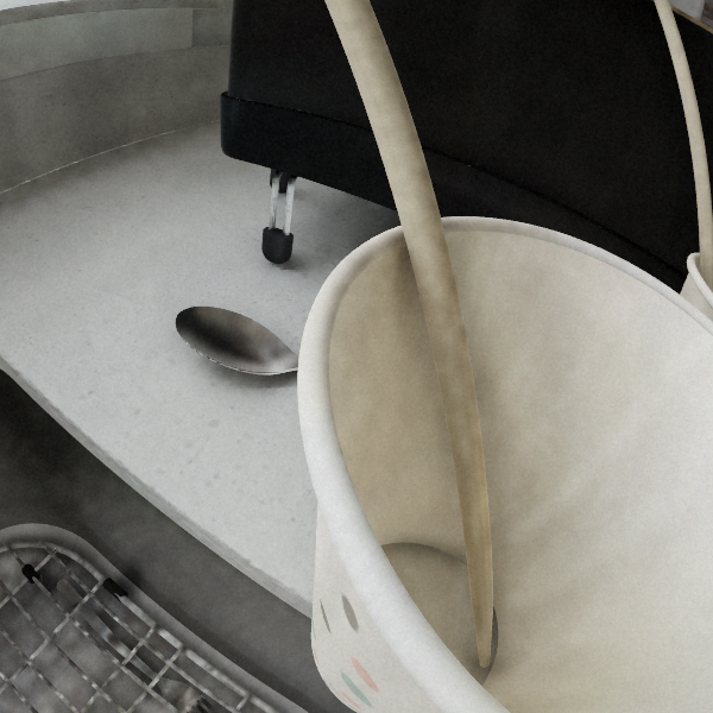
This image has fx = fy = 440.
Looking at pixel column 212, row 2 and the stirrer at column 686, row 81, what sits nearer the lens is the stirrer at column 686, row 81.
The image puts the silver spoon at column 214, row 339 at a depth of 18.8 cm.
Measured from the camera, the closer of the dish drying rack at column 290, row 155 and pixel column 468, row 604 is pixel column 468, row 604.
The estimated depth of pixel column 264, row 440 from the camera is 16.3 cm.
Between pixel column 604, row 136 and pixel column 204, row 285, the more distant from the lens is pixel column 204, row 285.
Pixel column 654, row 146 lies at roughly 13.6 cm from the camera.
